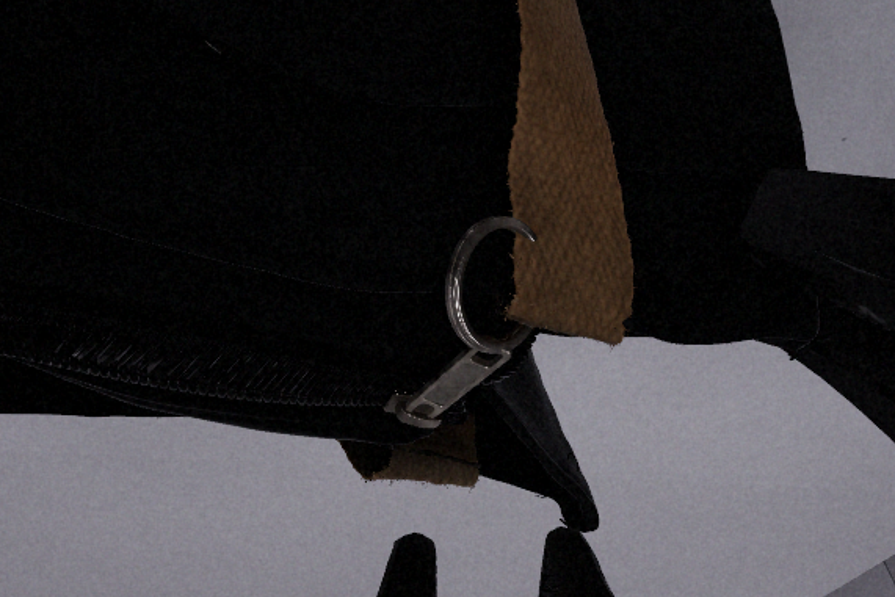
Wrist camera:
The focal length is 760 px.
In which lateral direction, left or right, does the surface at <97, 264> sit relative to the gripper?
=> Left, judging by the image.
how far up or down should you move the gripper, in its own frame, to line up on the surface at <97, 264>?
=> The surface at <97, 264> is 2.0 inches up.
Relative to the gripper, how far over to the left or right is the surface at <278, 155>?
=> Estimate: 1.4 inches left.
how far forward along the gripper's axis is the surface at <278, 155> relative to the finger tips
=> Close to 1.4 inches.
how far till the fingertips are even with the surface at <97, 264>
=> Estimated 0.6 inches.
